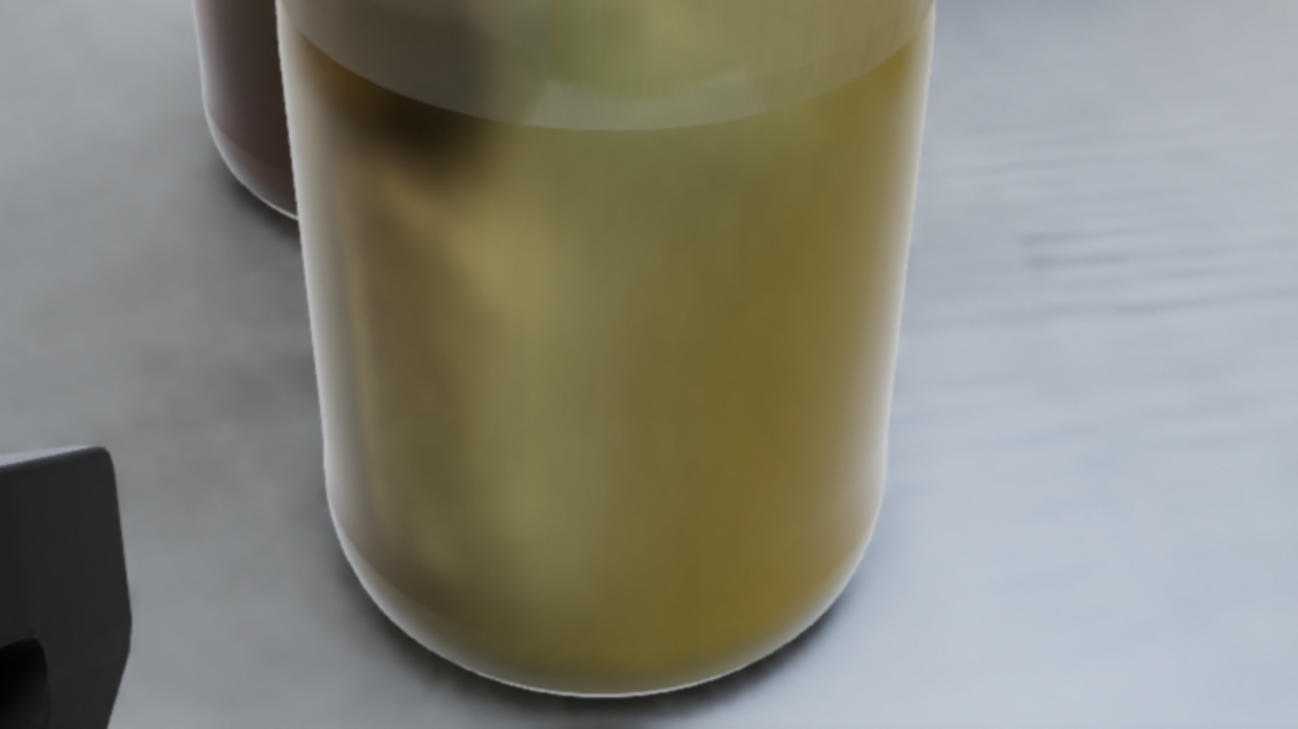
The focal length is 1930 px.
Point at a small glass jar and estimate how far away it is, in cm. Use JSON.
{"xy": [621, 257], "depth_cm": 16.5}
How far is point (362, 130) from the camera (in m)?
0.166
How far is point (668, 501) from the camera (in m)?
0.183
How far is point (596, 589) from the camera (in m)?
0.189
